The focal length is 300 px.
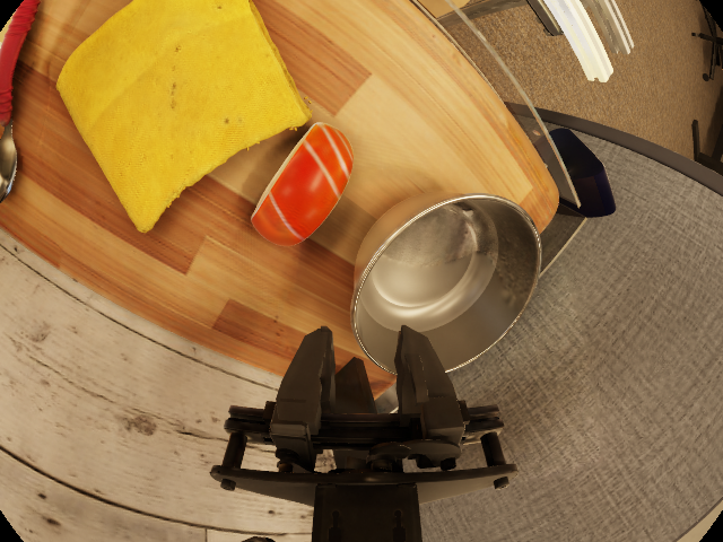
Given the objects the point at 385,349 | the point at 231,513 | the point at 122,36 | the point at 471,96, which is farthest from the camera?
the point at 385,349

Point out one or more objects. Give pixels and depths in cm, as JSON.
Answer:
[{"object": "silver metal bowl", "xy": [458, 264], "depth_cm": 20.0}, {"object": "yellow cloth", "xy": [201, 72], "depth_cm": 9.6}]

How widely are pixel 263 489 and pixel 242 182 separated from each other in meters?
0.13

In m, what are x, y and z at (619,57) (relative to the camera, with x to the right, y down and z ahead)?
(0.985, -0.817, 0.615)

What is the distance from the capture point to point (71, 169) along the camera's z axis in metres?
0.10

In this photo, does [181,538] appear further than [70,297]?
No

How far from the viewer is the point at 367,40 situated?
0.376ft

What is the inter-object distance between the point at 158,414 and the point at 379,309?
151mm

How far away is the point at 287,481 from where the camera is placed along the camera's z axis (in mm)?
68

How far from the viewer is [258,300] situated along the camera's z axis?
0.575 feet

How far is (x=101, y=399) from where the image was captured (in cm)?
9.9

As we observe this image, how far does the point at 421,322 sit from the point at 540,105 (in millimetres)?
859

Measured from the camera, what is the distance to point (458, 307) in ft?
0.69

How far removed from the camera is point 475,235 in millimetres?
190

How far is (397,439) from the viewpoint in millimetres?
87

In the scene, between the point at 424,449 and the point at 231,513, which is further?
the point at 231,513

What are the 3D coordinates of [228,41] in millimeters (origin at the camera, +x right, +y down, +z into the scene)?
(-56, -98, 92)

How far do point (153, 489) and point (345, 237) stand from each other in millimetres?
168
